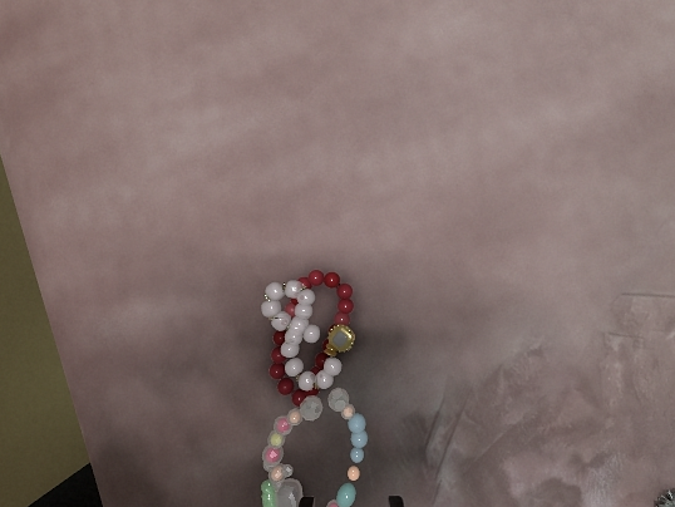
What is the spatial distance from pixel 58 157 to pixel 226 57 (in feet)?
0.410

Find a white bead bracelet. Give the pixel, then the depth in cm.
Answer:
(323,380), 17.1 cm

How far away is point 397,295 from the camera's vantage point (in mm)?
188

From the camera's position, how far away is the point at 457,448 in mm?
180

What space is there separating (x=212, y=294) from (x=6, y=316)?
92.5cm

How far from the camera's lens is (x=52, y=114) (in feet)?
0.697

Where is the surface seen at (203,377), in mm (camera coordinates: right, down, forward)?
(-81, 77, 195)

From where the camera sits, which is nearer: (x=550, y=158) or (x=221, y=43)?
(x=550, y=158)

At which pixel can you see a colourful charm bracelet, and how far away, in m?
[274, 500], 0.179 m

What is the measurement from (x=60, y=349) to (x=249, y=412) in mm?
138

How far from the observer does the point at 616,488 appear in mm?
175

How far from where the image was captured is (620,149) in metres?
0.174

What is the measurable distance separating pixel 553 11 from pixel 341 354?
259 millimetres

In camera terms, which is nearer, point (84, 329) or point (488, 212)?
point (488, 212)

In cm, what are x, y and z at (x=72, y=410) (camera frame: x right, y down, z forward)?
(-61.7, 37.2, 76.1)

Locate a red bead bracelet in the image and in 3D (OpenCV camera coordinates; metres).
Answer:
[345, 303], at (0.006, 0.030, 0.181)

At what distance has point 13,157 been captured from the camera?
0.736ft

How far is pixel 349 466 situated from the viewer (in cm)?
18.5

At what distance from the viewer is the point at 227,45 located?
20.5cm
